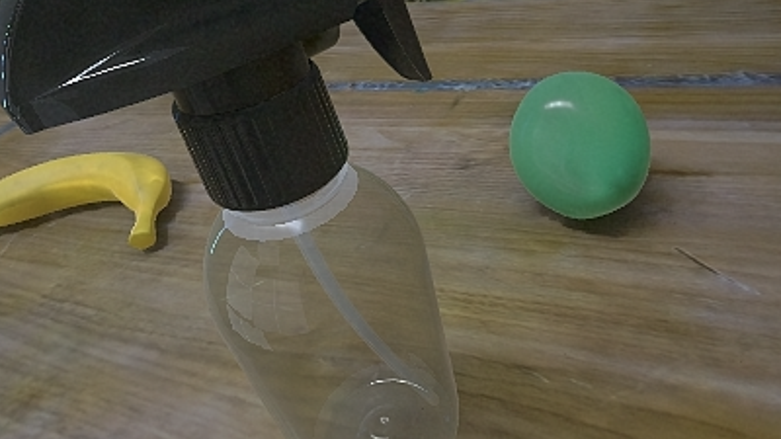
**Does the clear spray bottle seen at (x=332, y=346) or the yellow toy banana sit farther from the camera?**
The yellow toy banana.

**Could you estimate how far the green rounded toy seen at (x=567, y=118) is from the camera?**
8.8in.

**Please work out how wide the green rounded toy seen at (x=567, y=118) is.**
2.6in.

